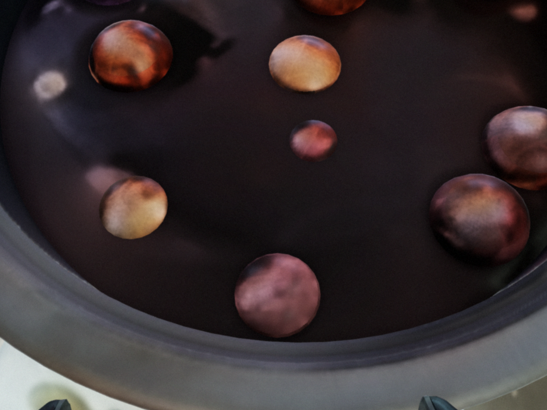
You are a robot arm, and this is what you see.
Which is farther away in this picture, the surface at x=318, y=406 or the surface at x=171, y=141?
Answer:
surface at x=171, y=141
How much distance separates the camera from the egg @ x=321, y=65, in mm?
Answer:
289
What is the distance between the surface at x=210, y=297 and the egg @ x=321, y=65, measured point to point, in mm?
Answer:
131
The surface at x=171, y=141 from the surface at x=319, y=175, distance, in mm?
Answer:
76
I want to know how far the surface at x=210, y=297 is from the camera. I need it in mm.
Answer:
249
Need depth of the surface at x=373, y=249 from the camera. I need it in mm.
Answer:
257
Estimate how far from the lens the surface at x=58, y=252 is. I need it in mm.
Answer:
259
